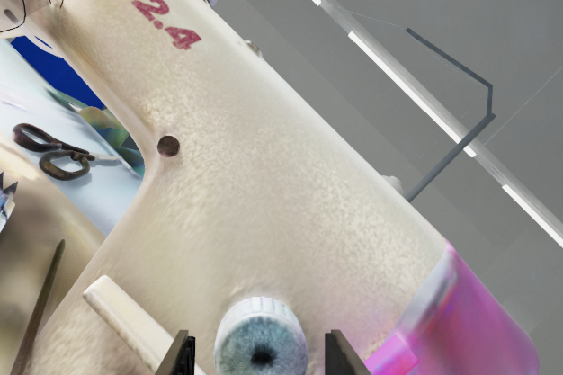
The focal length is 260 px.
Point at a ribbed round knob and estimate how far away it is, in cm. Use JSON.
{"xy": [255, 342], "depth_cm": 11.3}
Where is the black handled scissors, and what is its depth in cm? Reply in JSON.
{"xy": [67, 148], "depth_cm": 36.0}
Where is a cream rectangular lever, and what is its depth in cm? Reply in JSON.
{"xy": [127, 316], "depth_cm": 11.8}
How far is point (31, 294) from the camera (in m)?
0.170
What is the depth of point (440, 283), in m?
0.136
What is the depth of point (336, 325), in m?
0.136
